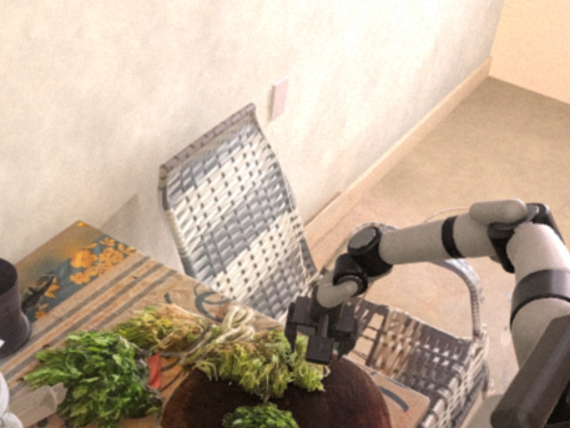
Tell me the distance from the viewpoint to the point at (198, 388). Reply in plain English. -> 1.66 m.
dist the point at (454, 401) to the point at (520, 389)? Reply in plain English. -> Roughly 1.58 m.
I'd like the distance from the camera to the point at (280, 404). Reply in plain English. -> Somewhere near 1.65 m.
Which has the lower depth value, the point at (454, 401) or the point at (520, 389)? Reply in plain English. -> Going with the point at (520, 389).
